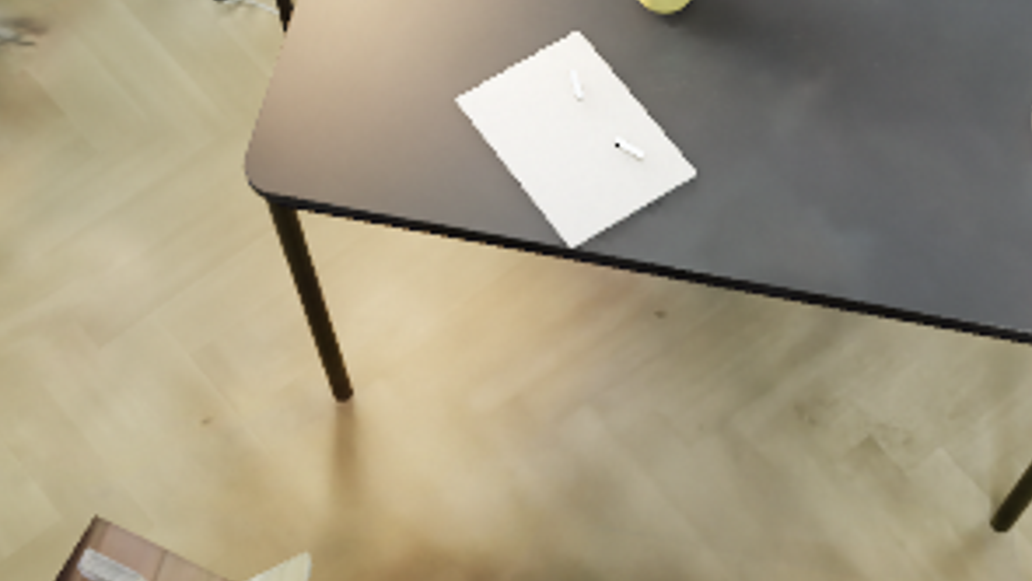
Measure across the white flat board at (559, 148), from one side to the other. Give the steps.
Actual span ≈ 21.4 cm
Edges: (518, 181), (630, 94)
Span in the image = √((630 − 518)² + (181 − 94)²) = 142 px
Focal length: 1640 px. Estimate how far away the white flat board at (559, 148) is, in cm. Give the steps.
Depth = focal length × actual span / span in the image = 1640 × 21.4 / 142 = 247.2 cm
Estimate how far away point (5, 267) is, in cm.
312.3
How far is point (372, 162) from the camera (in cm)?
233.1
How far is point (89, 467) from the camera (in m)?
2.965
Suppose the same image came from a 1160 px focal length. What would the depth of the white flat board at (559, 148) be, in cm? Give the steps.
Depth = focal length × actual span / span in the image = 1160 × 21.4 / 142 = 174.8 cm
